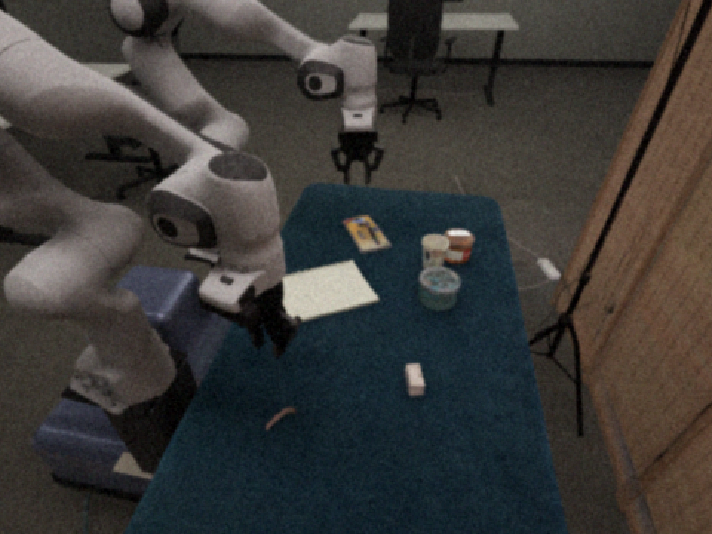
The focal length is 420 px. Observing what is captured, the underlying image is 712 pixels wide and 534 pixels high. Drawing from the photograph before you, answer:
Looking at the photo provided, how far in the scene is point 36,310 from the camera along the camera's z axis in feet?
1.965

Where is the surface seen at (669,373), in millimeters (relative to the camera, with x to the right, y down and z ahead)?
(889, 302, 1261)

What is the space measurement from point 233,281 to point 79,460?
1011 mm

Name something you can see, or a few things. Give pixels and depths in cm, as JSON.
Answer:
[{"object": "white paper cup", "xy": [435, 246], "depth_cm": 122.1}, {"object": "yellow razor package", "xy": [364, 227], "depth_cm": 137.2}, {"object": "light stand", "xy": [567, 316], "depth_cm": 156.2}, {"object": "clear round tub", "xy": [429, 298], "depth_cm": 107.1}, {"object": "notebook", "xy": [318, 298], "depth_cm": 109.9}]

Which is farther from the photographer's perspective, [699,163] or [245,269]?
[699,163]

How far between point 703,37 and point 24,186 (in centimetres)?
166.0

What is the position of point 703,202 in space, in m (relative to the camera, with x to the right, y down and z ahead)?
(0.921, -0.172, 1.184)

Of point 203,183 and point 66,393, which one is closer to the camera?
point 203,183

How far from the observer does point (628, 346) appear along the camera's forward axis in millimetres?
1491

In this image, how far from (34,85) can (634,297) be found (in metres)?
1.677

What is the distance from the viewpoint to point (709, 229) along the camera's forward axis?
115.6 cm

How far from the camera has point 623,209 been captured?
157.1 cm

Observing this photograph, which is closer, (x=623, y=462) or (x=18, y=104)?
(x=18, y=104)

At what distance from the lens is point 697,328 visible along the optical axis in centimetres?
116.8

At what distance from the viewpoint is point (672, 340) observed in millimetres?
1263

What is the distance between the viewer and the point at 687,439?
1.148 metres

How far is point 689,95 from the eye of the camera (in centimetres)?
126.7

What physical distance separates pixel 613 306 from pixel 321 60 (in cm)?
137.0
